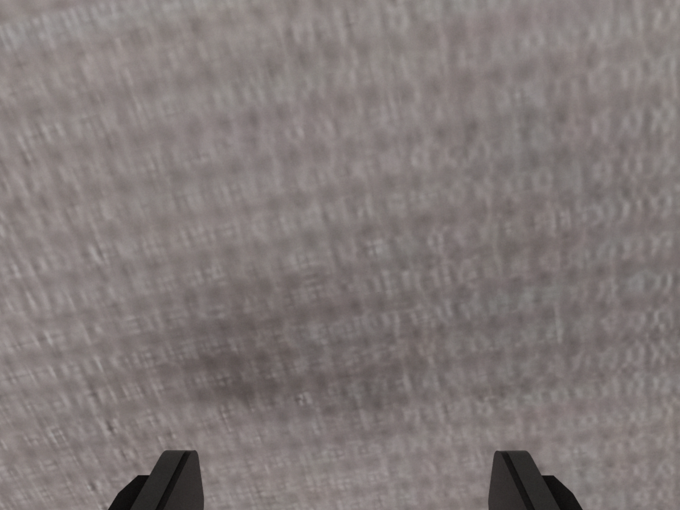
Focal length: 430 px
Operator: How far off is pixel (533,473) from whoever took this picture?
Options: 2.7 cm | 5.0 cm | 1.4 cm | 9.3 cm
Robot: 9.3 cm
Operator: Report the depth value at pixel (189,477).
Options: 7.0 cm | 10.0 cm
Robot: 10.0 cm
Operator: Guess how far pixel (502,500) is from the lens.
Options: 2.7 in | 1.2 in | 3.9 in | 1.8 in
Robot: 3.9 in
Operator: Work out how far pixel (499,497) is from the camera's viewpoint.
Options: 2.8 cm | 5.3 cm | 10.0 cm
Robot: 10.0 cm
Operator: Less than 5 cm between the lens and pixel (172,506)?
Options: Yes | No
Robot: No
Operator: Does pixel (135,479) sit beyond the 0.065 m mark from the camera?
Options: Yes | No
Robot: Yes
